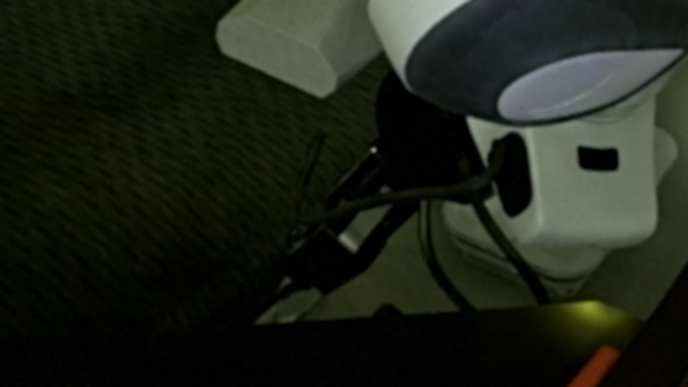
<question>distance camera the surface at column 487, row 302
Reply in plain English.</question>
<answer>About 79.8 cm.</answer>
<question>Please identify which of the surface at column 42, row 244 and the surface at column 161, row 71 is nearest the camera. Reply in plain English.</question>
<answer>The surface at column 42, row 244 is closest.</answer>
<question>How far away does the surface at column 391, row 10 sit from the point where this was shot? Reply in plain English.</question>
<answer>Close to 40.5 cm.</answer>
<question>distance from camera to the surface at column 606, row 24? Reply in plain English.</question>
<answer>About 39.0 cm from the camera.</answer>
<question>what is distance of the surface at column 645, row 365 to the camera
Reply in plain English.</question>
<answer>Around 30.6 cm.</answer>
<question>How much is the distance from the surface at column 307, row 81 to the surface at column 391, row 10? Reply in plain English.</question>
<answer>That's roughly 11.1 cm.</answer>
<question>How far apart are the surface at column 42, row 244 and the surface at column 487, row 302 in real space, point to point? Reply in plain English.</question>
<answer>Roughly 29.7 cm in a straight line.</answer>
